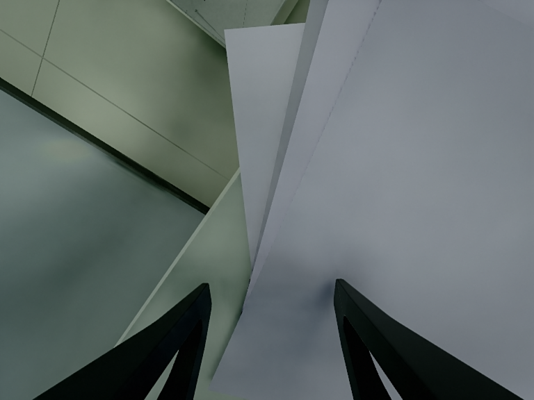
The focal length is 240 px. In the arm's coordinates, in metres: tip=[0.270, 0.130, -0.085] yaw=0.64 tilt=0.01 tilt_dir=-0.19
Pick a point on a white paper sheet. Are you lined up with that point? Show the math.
White paper sheet: at (345, 38)
Spot straight below the gripper: (271, 285)
Gap right in the image ≈ 0.024 m
Gap up in the image ≈ 0.097 m
Image right, in the arm's axes = (cos(yaw), sin(yaw)) = (cos(0.64), sin(0.64)) = (0.802, 0.597)
Image up, in the arm's axes = (-sin(yaw), cos(yaw)) = (-0.597, 0.802)
Move = gap right · image right + gap up · image up = 0.024 · (0.802, 0.597) + 0.097 · (-0.597, 0.802) = (-0.039, 0.092) m
New position = tip + move = (0.270, 0.130) + (-0.039, 0.092) = (0.231, 0.222) m
Distance to move = √((-0.039)² + 0.092²) = 0.100 m
Lined up (within 0.02 m)? 0.100 ≥ 0.02, so no
